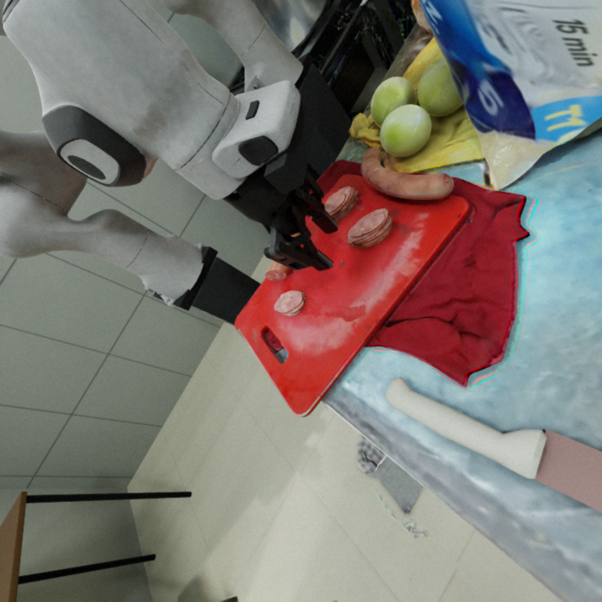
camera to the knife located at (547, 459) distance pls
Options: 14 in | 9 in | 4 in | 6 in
9 in
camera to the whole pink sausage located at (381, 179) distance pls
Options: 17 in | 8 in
17 in
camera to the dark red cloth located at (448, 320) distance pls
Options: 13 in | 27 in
13 in
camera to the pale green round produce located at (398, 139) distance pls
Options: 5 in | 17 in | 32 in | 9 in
17 in
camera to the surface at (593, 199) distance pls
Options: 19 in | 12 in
12 in
